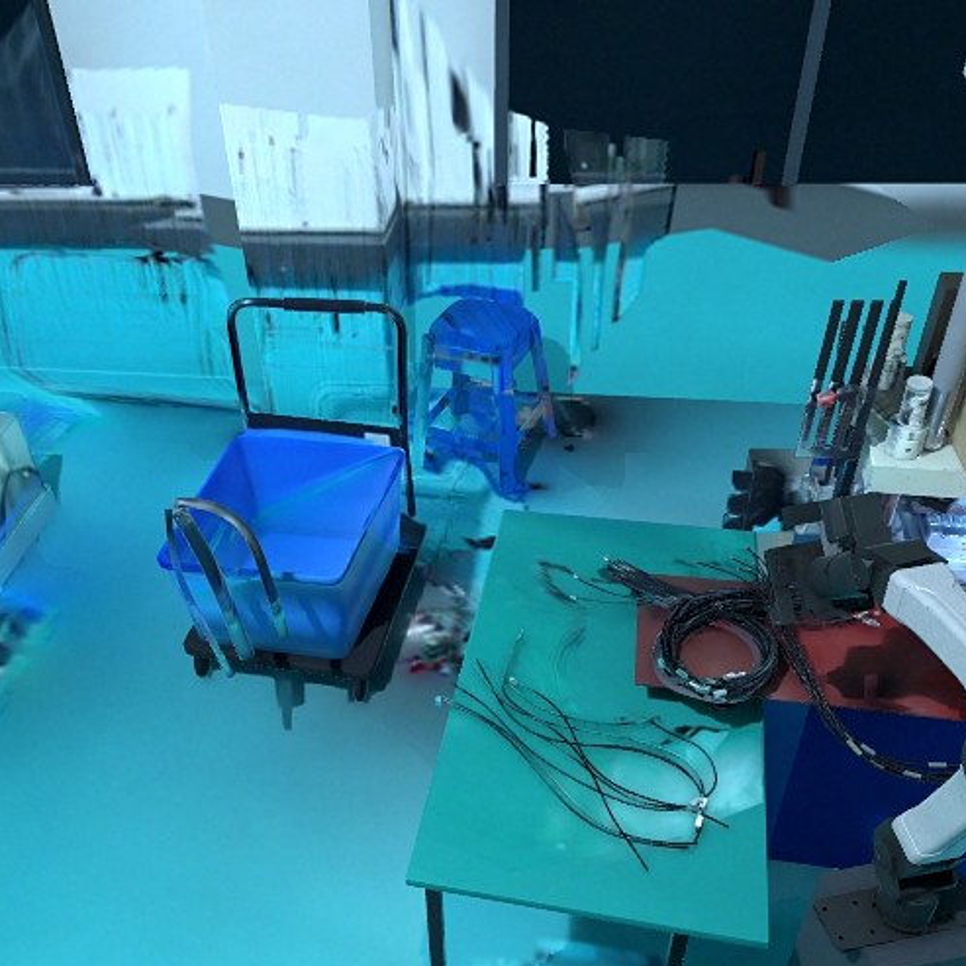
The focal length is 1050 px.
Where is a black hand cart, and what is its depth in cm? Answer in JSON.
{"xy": [345, 306], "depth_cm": 268.0}
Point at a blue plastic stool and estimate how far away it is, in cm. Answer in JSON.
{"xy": [498, 345], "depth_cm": 308.2}
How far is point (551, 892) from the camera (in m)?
1.442
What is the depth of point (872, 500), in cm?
123.4
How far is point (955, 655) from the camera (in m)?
1.078
